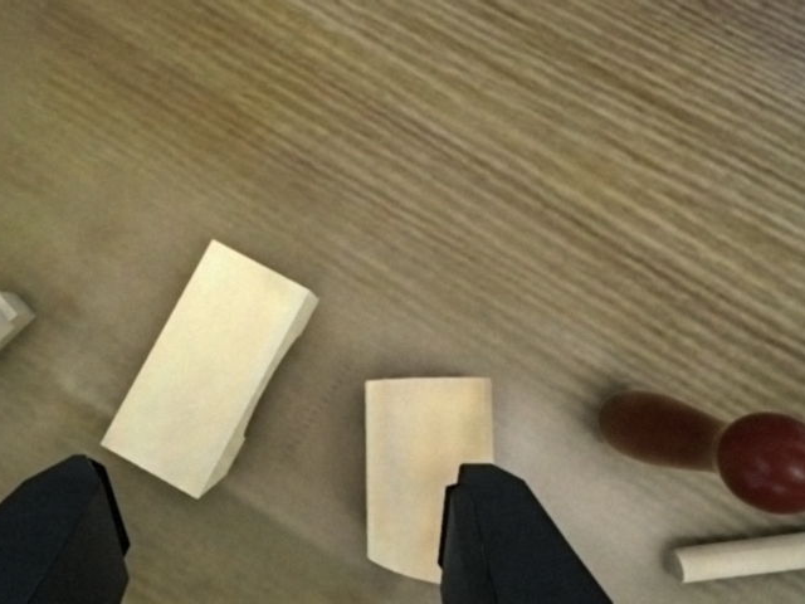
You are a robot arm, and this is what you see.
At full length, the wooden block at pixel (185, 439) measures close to 60 mm.
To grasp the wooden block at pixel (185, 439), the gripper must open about 30 mm.
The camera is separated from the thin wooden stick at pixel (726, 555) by 158 mm.
